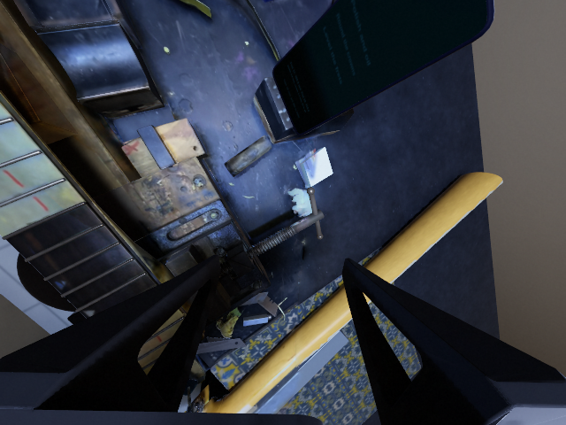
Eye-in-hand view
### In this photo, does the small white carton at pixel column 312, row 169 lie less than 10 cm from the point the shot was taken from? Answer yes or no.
No.

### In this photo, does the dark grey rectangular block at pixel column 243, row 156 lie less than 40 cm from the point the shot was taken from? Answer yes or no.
Yes.

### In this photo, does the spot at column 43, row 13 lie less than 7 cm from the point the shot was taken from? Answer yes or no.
No.

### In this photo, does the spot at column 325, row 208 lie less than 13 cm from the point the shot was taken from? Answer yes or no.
No.

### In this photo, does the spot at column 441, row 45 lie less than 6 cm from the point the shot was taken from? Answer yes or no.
No.

